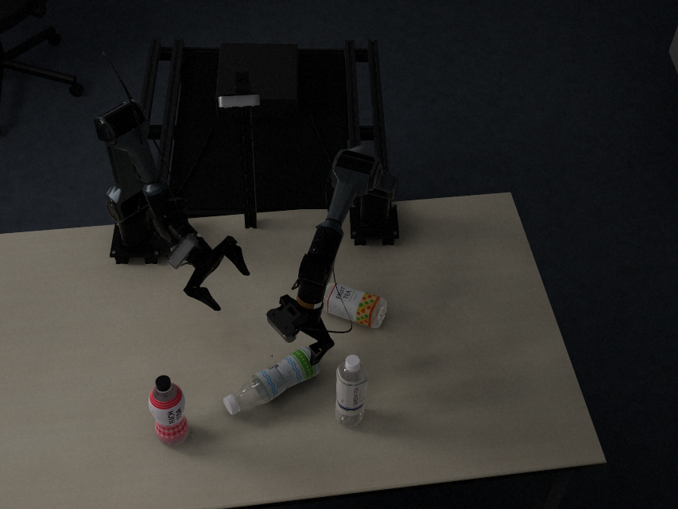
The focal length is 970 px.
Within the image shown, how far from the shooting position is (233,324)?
2.307 metres

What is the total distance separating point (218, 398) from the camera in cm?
217.1

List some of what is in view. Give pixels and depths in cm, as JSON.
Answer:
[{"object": "bottle", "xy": [254, 385], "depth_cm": 212.0}]

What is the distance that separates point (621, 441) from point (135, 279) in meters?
1.587

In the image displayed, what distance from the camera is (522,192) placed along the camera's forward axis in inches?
144.86

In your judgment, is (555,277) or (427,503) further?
(555,277)

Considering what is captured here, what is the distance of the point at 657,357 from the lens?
319.4 cm

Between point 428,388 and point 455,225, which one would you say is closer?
point 428,388

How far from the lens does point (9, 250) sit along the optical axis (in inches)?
96.01

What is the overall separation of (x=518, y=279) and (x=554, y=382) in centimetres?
31.1

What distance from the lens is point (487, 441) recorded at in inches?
83.40

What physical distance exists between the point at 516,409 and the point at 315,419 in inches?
17.89

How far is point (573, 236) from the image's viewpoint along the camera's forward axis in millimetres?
3539

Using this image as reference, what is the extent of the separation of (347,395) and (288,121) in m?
1.027

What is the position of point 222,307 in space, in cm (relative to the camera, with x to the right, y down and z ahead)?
(-28.1, 12.8, 233.9)

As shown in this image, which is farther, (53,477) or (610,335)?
(610,335)

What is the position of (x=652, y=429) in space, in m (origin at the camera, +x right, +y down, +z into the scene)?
(0.982, 0.550, 3.013)

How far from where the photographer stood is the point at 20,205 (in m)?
3.562
